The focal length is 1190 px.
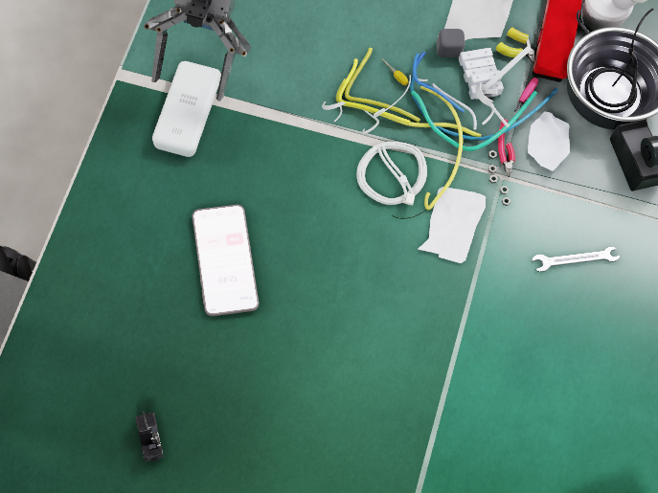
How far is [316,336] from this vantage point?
1708 millimetres

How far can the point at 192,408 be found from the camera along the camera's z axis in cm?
165.3

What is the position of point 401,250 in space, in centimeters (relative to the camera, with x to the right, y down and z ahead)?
(10.7, 0.6, 177.1)

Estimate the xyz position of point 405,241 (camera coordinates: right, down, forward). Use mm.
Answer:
(113, -7, 1777)

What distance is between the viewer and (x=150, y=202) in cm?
177.1

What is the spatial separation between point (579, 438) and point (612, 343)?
0.503 ft

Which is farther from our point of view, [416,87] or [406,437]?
[416,87]

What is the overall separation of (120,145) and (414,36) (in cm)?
50.2

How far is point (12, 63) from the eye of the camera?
106.44 inches

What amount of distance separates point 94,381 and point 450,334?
0.510 m

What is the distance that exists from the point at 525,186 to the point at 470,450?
422mm

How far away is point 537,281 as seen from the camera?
5.799 feet

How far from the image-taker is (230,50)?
1723 mm

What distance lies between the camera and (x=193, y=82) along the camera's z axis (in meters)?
1.822

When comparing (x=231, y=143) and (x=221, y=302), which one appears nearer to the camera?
(x=221, y=302)

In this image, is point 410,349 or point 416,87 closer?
point 410,349

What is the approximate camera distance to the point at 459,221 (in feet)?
5.884
